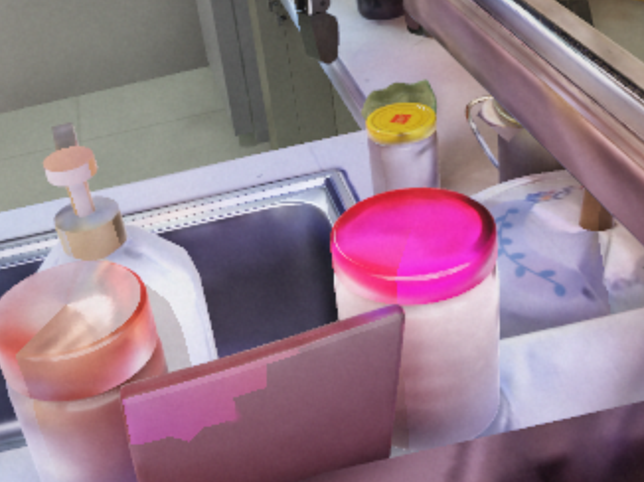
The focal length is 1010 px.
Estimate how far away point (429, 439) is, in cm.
50.1
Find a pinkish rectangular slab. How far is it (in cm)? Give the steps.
Position in the image: (204, 421)
Edges: (130, 451), (398, 378)
Size in pixels = sqrt((398 - 130)^2 + (451 - 378)^2) = 278 px
Actual size ≈ 12.5 cm
Distance = focal length * actual size / size in pixels = 1010 * 12.5 / 278 = 45.4 cm
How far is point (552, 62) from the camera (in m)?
0.649
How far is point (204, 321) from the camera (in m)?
0.581
